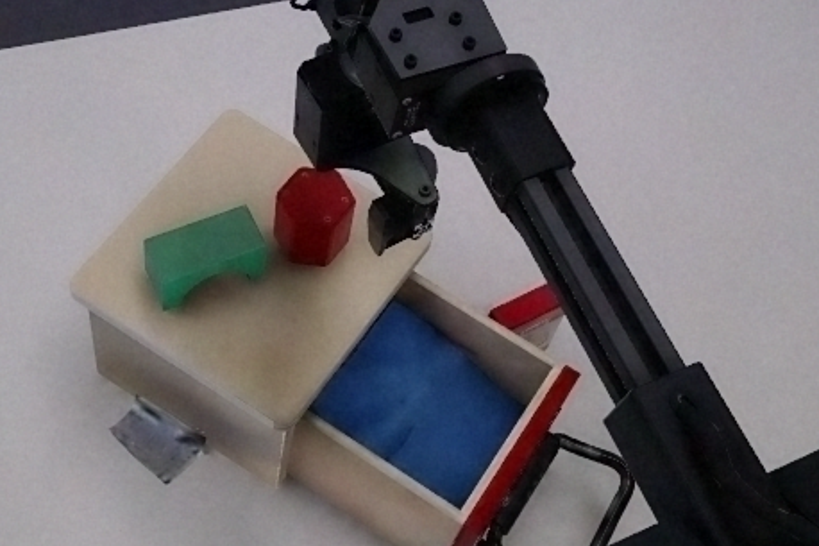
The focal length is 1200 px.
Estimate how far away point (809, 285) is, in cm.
82.4
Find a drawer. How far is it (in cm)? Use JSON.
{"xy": [381, 505], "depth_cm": 65.9}
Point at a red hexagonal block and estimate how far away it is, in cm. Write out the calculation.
Position in the image: (313, 219)
Edge pixels: (275, 212), (352, 221)
Apparent span = sqrt((352 - 275)^2 + (221 - 212)^2) = 78 px
True span: about 4.2 cm
Depth = focal length * true span / apparent span = 1200 * 4.2 / 78 = 64.6 cm
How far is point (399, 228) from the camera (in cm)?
56.0
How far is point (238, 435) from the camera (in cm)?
67.5
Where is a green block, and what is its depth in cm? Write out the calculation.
Position in the image: (177, 255)
Edge pixels: (148, 277), (260, 236)
Apparent span = sqrt((260 - 148)^2 + (277 - 236)^2) = 119 px
True span: about 6.5 cm
Depth = focal length * true span / apparent span = 1200 * 6.5 / 119 = 65.5 cm
